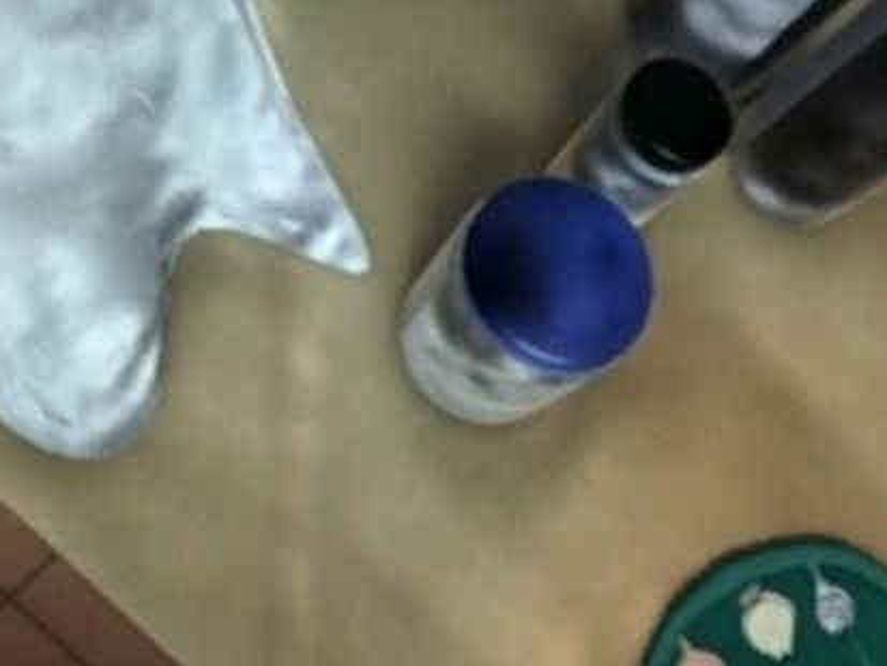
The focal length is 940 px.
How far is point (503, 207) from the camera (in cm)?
33.7
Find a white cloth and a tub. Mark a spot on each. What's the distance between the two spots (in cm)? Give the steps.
White cloth: pixel (102, 112), depth ~ 38.4 cm
Tub: pixel (505, 331), depth ~ 32.9 cm
Gap in the image plane ~ 19.2 cm
Depth gap = 38.4 - 32.9 = 5.5 cm
Straight-line distance = sqrt(gap in the image plane**2 + depth gap**2) = sqrt(19.2**2 + 5.5**2) = 20.0 cm
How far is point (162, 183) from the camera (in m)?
0.381
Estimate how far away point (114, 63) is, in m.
0.380
